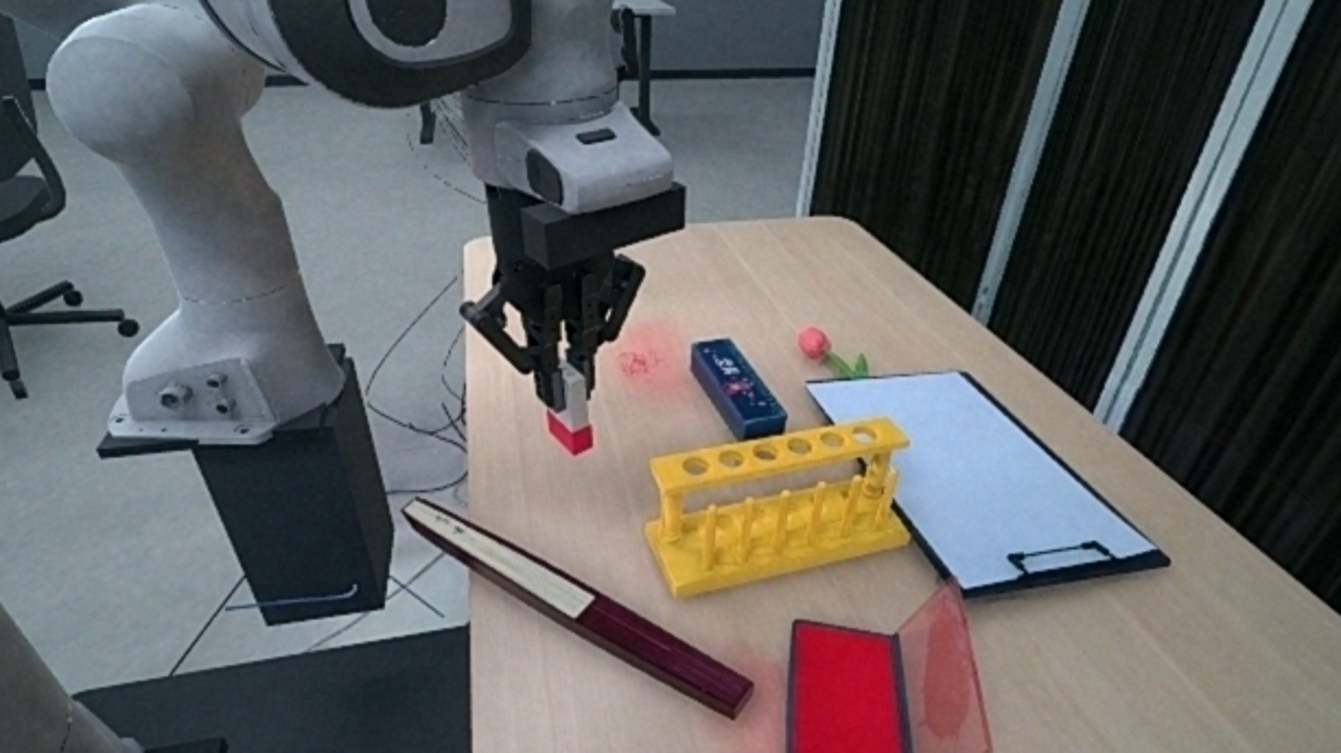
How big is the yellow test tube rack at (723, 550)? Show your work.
Real size ≈ 21.6 cm
Edges: (645, 531), (896, 485)
Size in pixels = √((896 − 645)² + (531 − 485)²) = 255 px
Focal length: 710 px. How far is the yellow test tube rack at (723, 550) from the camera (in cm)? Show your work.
Depth = focal length × real size / size in pixels = 710 × 21.6 / 255 = 60.1 cm
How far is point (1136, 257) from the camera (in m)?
1.123
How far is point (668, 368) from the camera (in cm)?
85.9
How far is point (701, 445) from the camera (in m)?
0.738
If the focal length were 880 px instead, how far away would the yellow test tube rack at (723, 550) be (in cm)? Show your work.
Depth = focal length × real size / size in pixels = 880 × 21.6 / 255 = 74.5 cm
